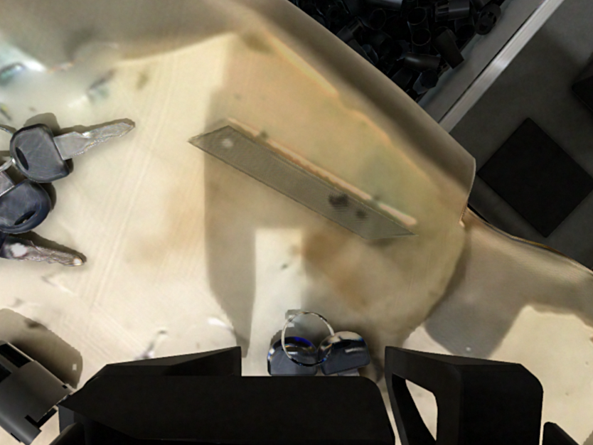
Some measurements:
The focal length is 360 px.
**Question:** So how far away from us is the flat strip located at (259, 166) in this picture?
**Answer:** approximately 0.159 metres

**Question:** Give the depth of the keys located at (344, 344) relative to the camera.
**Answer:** approximately 0.162 metres

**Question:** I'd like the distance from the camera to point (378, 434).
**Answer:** approximately 0.064 metres

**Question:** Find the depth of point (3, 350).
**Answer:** approximately 0.164 metres

